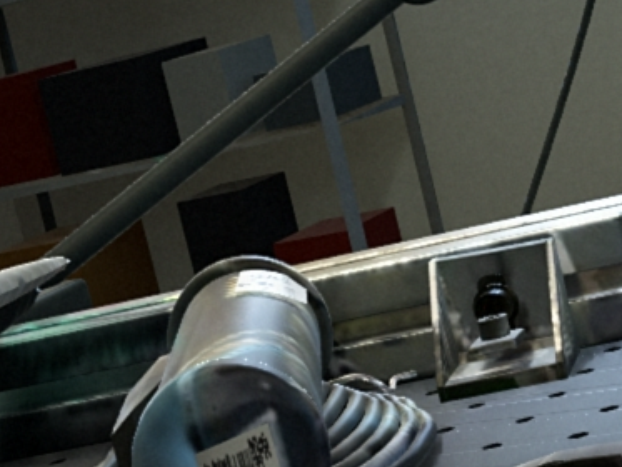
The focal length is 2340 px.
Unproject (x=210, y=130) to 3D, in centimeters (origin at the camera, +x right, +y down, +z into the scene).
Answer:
(-4.7, -4.8, 109.3)

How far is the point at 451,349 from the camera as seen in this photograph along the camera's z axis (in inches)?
28.51

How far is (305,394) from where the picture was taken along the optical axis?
0.572m

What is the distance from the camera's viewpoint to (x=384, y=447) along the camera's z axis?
620 mm

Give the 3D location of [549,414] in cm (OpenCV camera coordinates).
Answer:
(6.7, 5.1, 65.4)

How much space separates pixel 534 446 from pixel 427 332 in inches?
4.92

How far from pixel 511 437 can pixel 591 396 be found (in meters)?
0.038

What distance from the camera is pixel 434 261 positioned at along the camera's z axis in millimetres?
731

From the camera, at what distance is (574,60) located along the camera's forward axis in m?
1.185

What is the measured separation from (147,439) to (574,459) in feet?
0.470

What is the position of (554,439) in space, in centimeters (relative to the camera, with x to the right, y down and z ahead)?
(6.5, 5.5, 62.3)

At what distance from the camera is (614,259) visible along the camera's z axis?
72.4cm

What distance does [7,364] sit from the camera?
2.537ft

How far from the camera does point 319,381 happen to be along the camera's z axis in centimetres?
63.8

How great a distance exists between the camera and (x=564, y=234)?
72.6 centimetres
